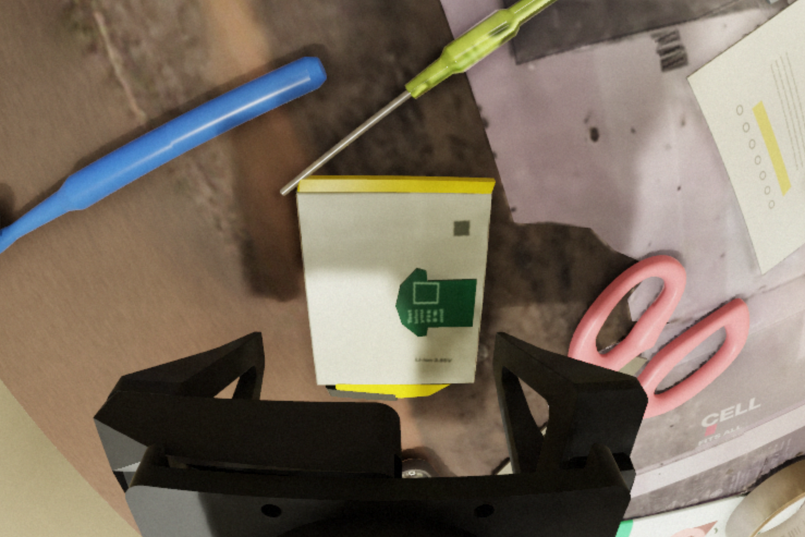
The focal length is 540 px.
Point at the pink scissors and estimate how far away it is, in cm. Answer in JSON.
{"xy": [641, 337], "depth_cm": 21.5}
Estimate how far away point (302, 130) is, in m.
0.186
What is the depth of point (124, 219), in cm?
20.3
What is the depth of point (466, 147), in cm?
18.8
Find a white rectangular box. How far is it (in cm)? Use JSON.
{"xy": [371, 331], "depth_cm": 21.9}
